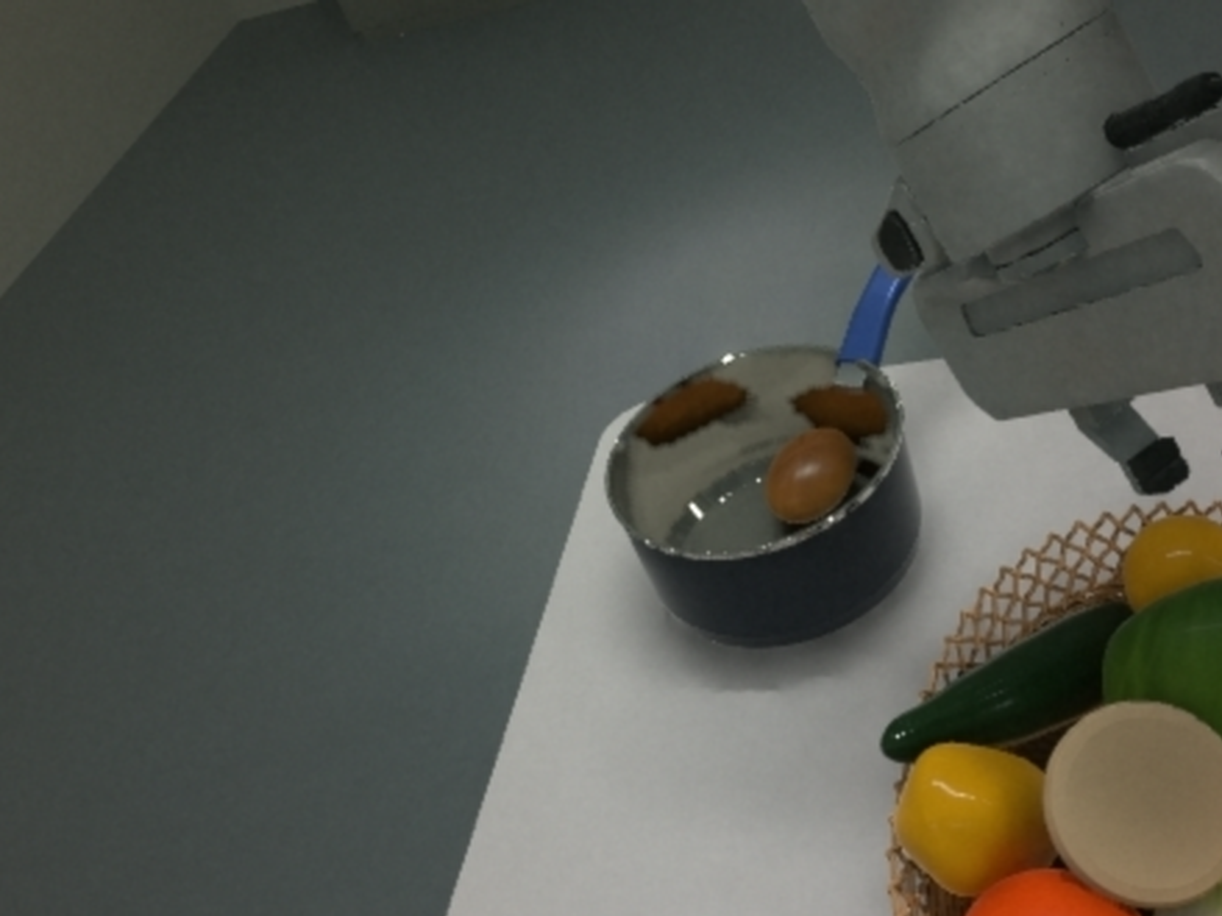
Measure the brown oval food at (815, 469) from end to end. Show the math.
Real size ≈ 6.5 cm
Opposite edges: (773, 512), (848, 437)
Size in the image = √((848 − 773)² + (512 − 437)²) = 106 px
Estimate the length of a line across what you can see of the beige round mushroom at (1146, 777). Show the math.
Real size ≈ 7.8 cm
Opposite edges: (1146, 701), (1146, 906)
Size in the image = 906 − 701 = 205 px
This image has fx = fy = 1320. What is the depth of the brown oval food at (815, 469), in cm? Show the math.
Distance = focal length × real size / size in the image = 1320 × 6.5 / 106 = 80.9 cm
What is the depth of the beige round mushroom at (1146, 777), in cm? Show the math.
Distance = focal length × real size / size in the image = 1320 × 7.8 / 205 = 50.2 cm
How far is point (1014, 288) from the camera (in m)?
0.499
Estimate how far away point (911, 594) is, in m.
0.727
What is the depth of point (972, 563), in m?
0.730
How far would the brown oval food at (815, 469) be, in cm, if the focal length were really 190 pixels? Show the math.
Distance = focal length × real size / size in the image = 190 × 6.5 / 106 = 11.7 cm
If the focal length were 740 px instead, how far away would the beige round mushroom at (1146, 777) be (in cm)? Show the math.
Distance = focal length × real size / size in the image = 740 × 7.8 / 205 = 28.2 cm
